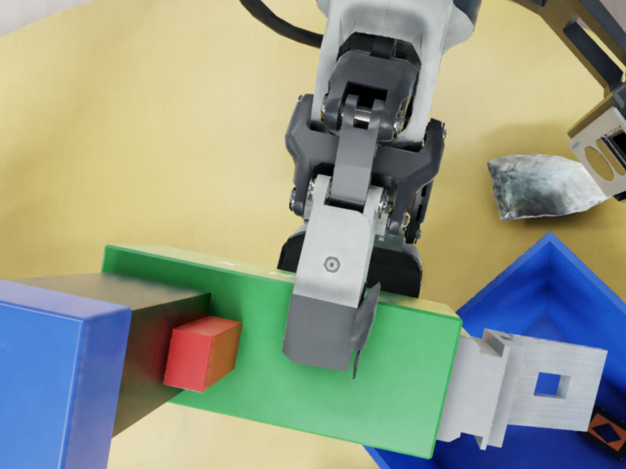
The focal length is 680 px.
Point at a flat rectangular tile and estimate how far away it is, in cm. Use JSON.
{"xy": [622, 431], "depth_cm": 35.5}
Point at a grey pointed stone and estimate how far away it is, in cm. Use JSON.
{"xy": [551, 188], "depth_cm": 37.3}
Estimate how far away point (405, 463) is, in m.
0.34
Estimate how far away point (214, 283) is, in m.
0.22
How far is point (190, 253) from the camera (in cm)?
26.3
